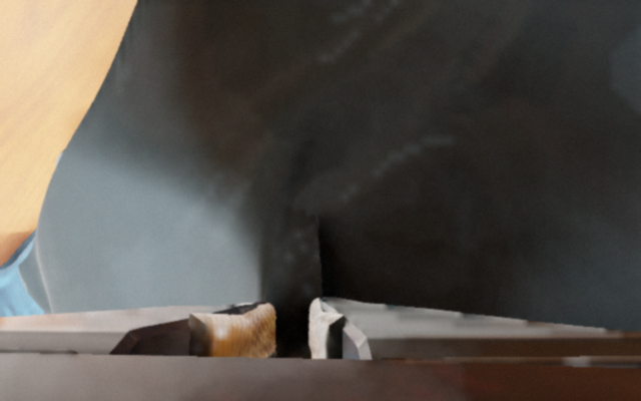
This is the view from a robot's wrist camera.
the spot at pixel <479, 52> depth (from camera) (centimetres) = 9.7
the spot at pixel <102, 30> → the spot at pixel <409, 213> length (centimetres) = 40.7
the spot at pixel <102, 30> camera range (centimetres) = 43.0
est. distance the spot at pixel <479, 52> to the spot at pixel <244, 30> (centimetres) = 6.2
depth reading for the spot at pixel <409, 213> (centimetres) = 9.9
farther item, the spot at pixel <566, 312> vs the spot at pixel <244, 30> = spot at pixel <244, 30>
